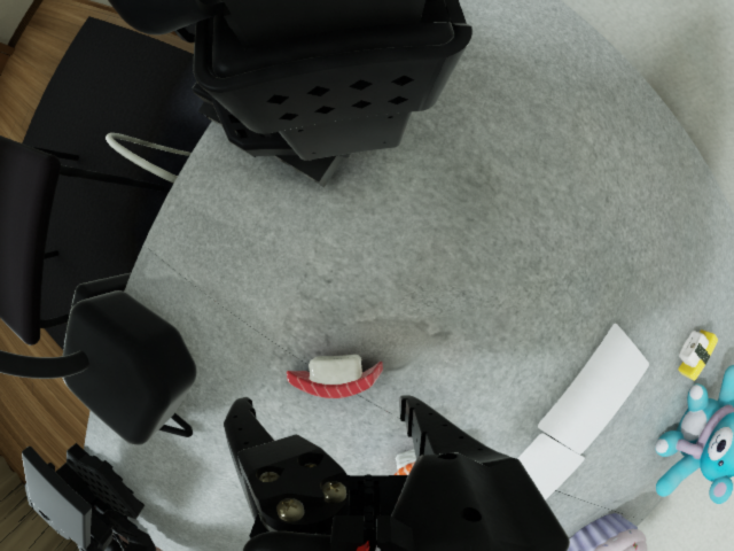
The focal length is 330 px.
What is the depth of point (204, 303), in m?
0.17
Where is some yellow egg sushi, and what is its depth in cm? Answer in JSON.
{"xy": [701, 342], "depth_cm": 15.9}
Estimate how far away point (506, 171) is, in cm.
16.3
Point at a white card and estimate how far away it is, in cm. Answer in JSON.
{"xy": [600, 377], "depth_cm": 17.7}
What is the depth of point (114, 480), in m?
0.18
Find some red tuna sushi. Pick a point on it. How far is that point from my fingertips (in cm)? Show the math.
Where the fingertips would meet: at (363, 398), depth: about 14.1 cm
Red tuna sushi: at (319, 380), depth: about 15.8 cm
Ahead = object depth - fingertip depth = 15.8 - 14.1 = 1.7 cm
Right of the fingertips: about -2.2 cm
Down from the fingertips: about -0.2 cm
Straight-line distance = sqrt(ahead^2 + right^2 + down^2) = sqrt(1.7^2 + (-2.2)^2 + (-0.2)^2) = 2.8 cm
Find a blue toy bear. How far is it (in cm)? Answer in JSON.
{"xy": [700, 420], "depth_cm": 16.2}
